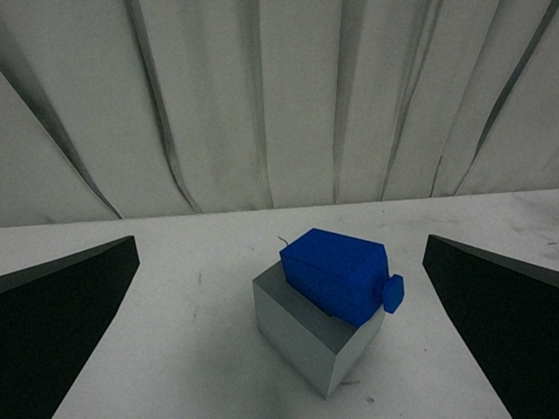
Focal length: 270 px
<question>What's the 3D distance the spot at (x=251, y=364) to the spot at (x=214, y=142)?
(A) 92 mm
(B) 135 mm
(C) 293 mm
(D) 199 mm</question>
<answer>C</answer>
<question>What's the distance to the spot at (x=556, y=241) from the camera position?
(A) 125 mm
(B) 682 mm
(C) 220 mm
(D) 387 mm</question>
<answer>D</answer>
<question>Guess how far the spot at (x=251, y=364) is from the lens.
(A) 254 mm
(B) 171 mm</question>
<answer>A</answer>
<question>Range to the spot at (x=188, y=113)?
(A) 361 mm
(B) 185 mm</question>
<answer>A</answer>
